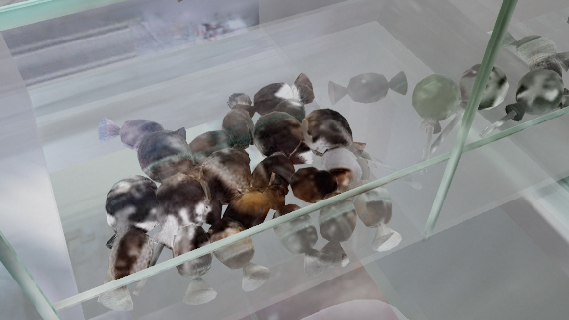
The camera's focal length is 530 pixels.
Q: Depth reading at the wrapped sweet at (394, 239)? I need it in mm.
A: 228 mm
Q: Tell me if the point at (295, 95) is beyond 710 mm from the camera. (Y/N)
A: N
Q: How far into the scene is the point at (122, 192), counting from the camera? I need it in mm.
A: 226 mm
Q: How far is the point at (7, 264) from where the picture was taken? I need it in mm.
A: 134 mm
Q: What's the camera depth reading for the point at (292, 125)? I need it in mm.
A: 256 mm
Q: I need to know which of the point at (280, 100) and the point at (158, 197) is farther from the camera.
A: The point at (280, 100)
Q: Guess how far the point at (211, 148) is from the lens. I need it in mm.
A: 256 mm
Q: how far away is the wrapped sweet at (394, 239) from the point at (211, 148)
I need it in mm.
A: 95 mm
